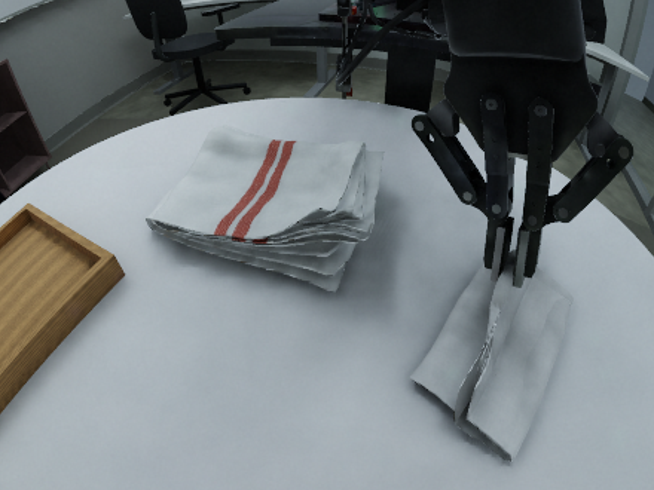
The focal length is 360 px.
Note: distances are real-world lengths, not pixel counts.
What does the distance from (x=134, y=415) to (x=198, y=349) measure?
0.201 ft

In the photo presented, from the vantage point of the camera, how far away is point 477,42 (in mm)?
137

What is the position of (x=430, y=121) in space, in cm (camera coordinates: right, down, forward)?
(6.0, -7.0, 19.1)

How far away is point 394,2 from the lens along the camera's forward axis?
0.631 m

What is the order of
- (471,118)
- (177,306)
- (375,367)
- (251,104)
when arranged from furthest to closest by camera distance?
1. (251,104)
2. (177,306)
3. (375,367)
4. (471,118)

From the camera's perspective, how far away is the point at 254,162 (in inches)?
12.76

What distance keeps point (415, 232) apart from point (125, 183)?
12.12 inches

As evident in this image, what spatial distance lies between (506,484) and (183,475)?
0.617ft

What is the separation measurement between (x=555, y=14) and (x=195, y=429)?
0.280 m

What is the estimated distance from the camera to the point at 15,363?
0.172m

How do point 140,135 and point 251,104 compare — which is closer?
point 140,135

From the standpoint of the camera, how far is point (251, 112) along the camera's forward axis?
468mm

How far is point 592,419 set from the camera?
18.4 cm

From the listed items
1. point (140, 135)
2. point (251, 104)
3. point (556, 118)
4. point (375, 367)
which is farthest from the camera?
point (251, 104)

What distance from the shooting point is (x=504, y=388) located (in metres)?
0.191

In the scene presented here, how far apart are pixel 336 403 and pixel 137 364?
0.134 metres

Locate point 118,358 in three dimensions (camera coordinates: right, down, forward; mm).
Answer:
(-142, 77, 207)

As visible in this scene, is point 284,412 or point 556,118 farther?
point 284,412

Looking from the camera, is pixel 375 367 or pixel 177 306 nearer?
pixel 375 367

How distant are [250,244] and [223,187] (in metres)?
0.070

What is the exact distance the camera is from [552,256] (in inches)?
11.45

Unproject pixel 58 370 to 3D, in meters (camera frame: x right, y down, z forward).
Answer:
(-0.190, 0.089, 0.194)

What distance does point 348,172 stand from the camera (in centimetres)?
28.2
